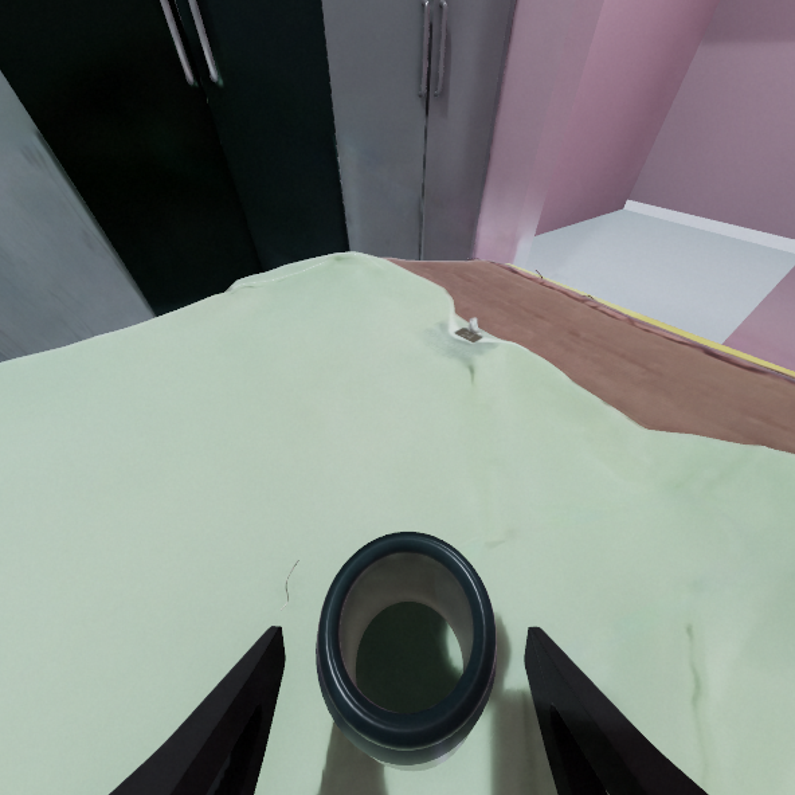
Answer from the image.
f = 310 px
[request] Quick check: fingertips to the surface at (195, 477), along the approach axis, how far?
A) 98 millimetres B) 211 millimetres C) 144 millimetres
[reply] A) 98 millimetres
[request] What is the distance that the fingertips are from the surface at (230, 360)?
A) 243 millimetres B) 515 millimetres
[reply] A) 243 millimetres
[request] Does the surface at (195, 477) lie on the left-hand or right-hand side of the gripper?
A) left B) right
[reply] A) left
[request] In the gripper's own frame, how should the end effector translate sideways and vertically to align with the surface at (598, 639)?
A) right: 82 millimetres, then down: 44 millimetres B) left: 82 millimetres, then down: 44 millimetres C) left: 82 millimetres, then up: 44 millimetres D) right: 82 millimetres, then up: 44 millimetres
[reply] A) right: 82 millimetres, then down: 44 millimetres
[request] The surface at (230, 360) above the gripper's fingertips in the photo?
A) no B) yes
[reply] B) yes
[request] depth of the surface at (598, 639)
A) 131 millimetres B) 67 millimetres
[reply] A) 131 millimetres
